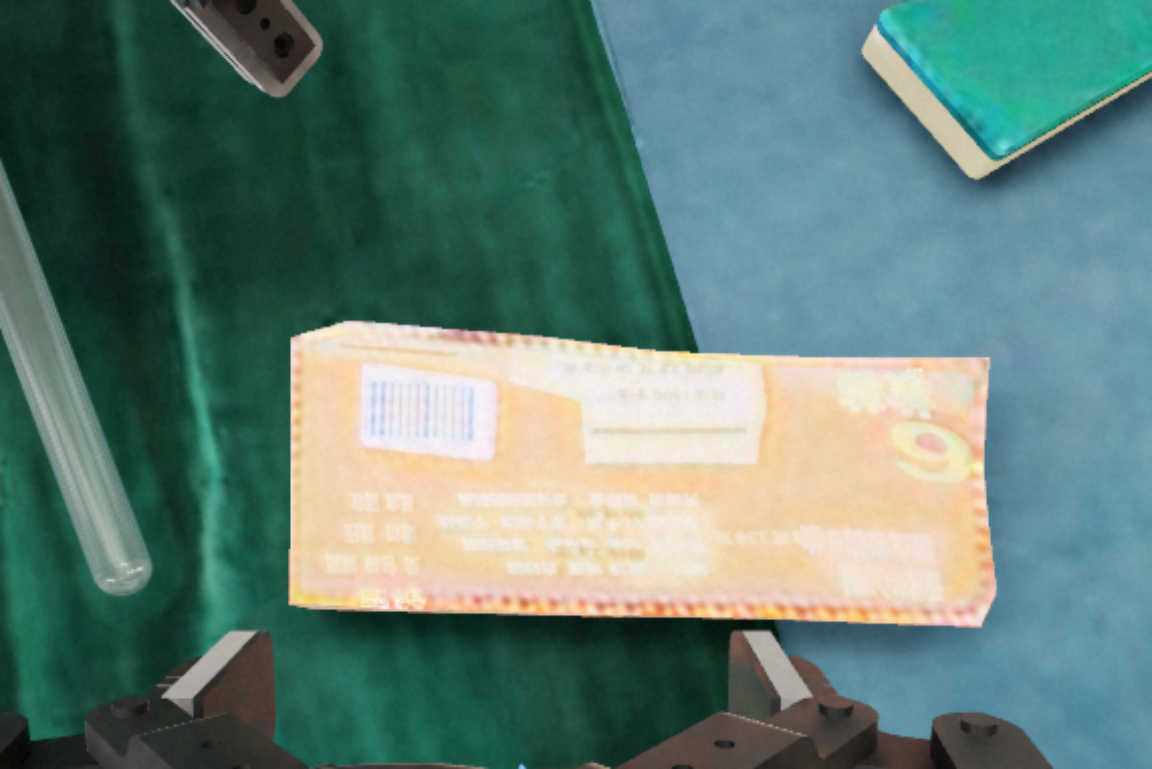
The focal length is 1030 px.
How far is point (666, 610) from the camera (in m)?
0.318
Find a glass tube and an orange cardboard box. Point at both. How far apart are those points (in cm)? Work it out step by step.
Glass tube: at (11, 269), depth: about 35.9 cm
Orange cardboard box: at (456, 428), depth: about 32.6 cm
Gap across the image: about 16.9 cm
Depth gap = 35.9 - 32.6 = 3.3 cm
Total distance = sqrt(gap across the image^2 + depth gap^2) = sqrt(16.9^2 + 3.3^2) = 17.2 cm
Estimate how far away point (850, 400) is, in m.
0.325
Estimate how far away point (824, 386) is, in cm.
32.6
